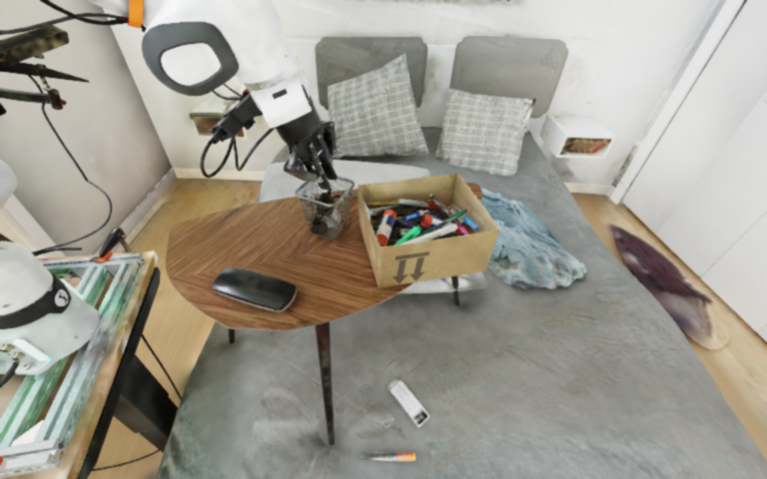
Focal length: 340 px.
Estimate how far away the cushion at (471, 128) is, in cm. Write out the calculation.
Actual size ≈ 44.9 cm
Edge pixels: (442, 123), (523, 138)
Size in pixels = √((523 - 442)² + (138 - 123)²) = 82 px
Distance from the camera = focal length × actual size / size in pixels = 340 × 44.9 / 82 = 186.2 cm
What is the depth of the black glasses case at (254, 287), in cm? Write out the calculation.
Actual size ≈ 6.3 cm
Edge pixels: (249, 304), (259, 273)
Size in pixels = √((259 - 249)² + (304 - 273)²) = 33 px
Distance from the camera = focal length × actual size / size in pixels = 340 × 6.3 / 33 = 64.9 cm
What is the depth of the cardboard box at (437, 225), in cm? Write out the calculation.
Actual size ≈ 25.7 cm
Edge pixels: (363, 237), (491, 217)
Size in pixels = √((491 - 363)² + (237 - 217)²) = 130 px
Distance from the camera = focal length × actual size / size in pixels = 340 × 25.7 / 130 = 67.2 cm
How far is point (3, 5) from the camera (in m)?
1.399
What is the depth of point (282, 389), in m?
0.958
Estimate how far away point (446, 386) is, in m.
0.988
